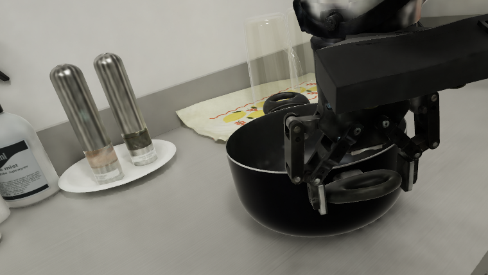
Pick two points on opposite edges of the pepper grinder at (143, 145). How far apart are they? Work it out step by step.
True size ~ 4.9 cm
Opposite edges: (128, 151), (152, 142)
Size in pixels = sqrt((152 - 128)**2 + (151 - 142)**2) = 26 px
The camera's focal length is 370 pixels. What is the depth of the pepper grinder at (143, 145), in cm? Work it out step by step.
Distance from the camera = focal length * true size / size in pixels = 370 * 4.9 / 26 = 69.7 cm
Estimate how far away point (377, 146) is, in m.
0.336
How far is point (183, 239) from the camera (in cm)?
51.0
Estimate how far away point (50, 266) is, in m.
0.504
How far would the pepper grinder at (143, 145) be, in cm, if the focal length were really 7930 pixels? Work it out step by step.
Distance from the camera = focal length * true size / size in pixels = 7930 * 4.9 / 26 = 1494.5 cm
